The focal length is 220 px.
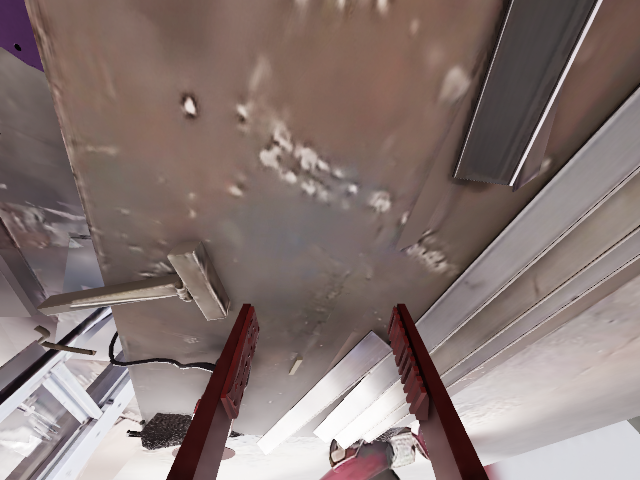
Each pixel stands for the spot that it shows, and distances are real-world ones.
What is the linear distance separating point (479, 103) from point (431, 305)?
0.789 feet

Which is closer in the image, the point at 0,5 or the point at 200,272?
the point at 200,272

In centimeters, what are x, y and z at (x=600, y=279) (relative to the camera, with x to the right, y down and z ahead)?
(32.6, 4.6, 25.9)

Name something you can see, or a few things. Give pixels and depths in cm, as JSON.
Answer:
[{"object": "long grey metal strip", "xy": [362, 357], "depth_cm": 35.4}, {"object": "black power cord", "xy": [206, 367], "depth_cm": 28.1}]

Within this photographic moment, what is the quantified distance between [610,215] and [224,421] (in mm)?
354

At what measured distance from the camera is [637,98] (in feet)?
0.56

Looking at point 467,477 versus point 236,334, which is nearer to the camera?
point 467,477

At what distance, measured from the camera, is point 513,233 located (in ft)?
0.77

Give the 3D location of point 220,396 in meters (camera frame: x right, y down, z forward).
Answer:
(-0.037, 0.059, 0.084)

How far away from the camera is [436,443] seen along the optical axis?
0.262 ft

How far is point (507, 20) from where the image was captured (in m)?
0.14

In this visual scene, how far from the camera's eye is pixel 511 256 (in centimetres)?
24.4

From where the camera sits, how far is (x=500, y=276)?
0.840ft

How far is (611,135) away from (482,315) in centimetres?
22.5

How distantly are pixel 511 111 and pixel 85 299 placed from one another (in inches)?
16.73

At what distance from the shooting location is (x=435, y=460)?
0.264ft

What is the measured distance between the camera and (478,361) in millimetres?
365

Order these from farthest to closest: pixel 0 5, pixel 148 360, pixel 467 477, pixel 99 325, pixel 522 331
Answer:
1. pixel 99 325
2. pixel 0 5
3. pixel 148 360
4. pixel 522 331
5. pixel 467 477
